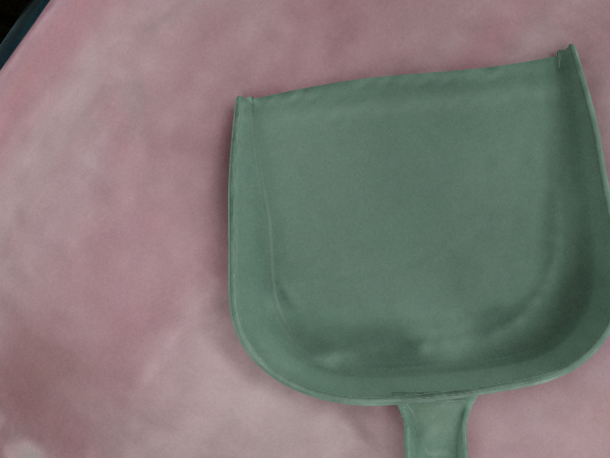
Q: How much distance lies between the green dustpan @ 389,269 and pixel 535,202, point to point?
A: Roughly 6.2 cm
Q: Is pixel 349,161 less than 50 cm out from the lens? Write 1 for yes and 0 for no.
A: 1
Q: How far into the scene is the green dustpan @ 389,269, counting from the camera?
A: Roughly 22.5 cm
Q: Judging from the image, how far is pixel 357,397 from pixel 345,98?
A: Roughly 11.6 cm
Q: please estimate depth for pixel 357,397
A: Roughly 19.2 cm
